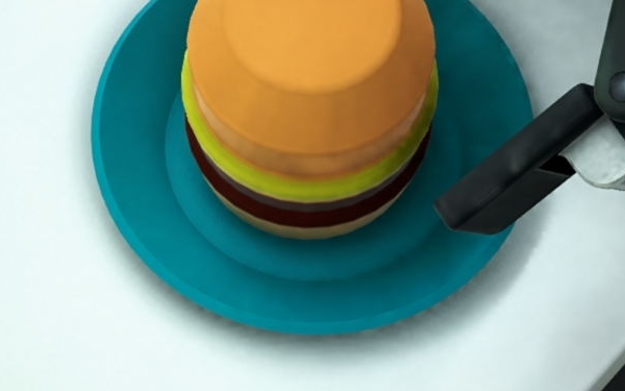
(1) I'd like the distance from the camera to the surface at (x=107, y=296). Use centimetres.
Solution: 39.9cm
(2) What's the depth to the toy burger at (x=297, y=84)? Use centimetres.
Solution: 35.1cm
(3) Depth of the surface at (x=310, y=263) from the viewer? Use centimetres.
Solution: 40.0cm
(4) How far away from the viewer does the surface at (x=321, y=258) sit? Use centimetres.
Solution: 40.1cm
(5) Find the depth of the surface at (x=580, y=379). Use centimetres.
Solution: 39.3cm
